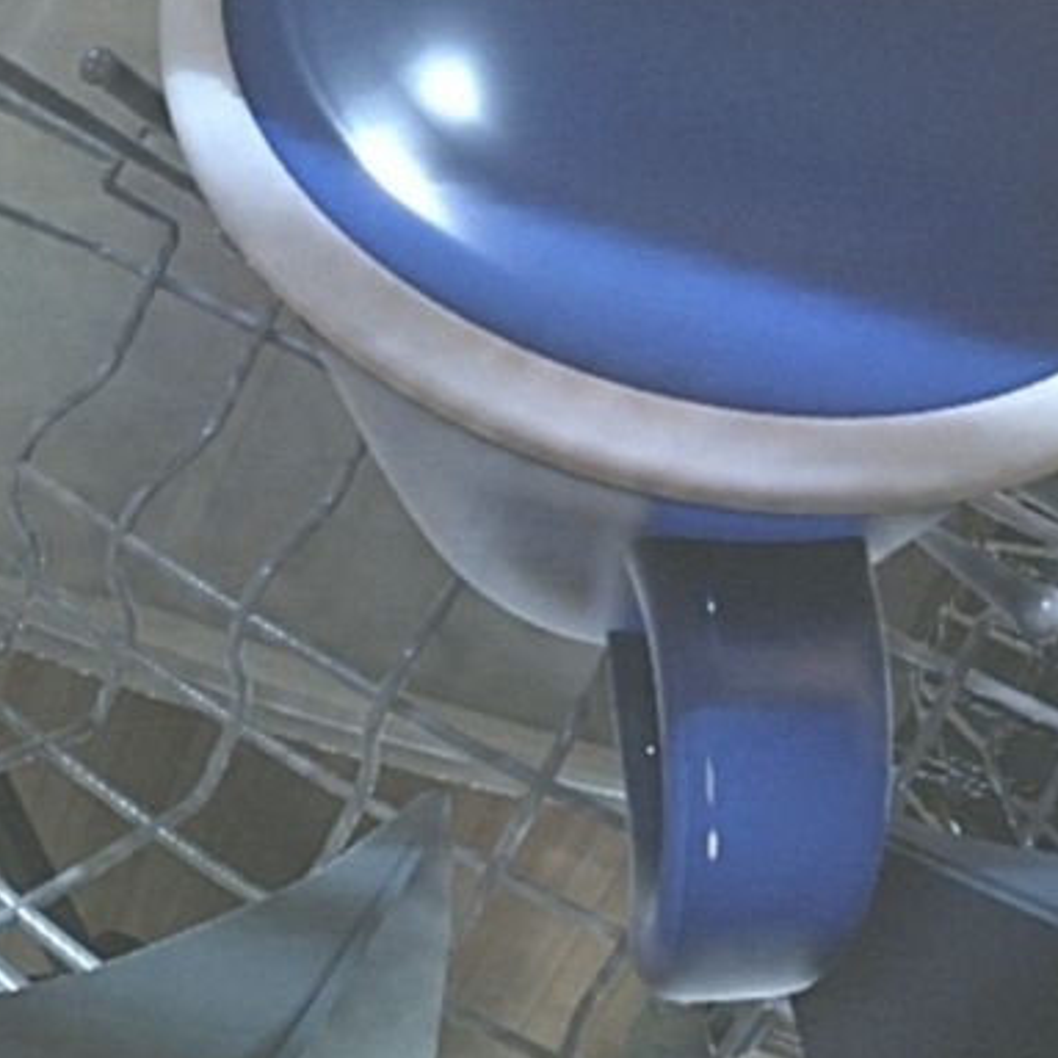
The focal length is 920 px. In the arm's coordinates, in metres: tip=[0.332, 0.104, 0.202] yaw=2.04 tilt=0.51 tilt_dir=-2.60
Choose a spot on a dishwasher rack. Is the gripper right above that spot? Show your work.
Dishwasher rack: at (672, 1034)
Going straight down, the gripper lands at: (562, 530)
Error right in the image ~ 0.023 m
Error up in the image ~ -0.096 m
Image right, in the arm's axes = (cos(yaw), sin(yaw)) = (cos(2.04), sin(2.04)) = (-0.452, 0.892)
Image up, in the arm's axes = (-sin(yaw), cos(yaw)) = (-0.892, -0.452)
Move = error right * image right + error up * image up = 0.023 * (-0.452, 0.892) + (-0.096) * (-0.892, -0.452) = (0.075, 0.064) m
Goal = tip + move = (0.332, 0.104) + (0.075, 0.064) = (0.407, 0.168) m
Distance to move = sqrt(0.075**2 + 0.064**2) = 0.099 m
Lined up (within 0.02 m)? 0.099 >= 0.02, so no
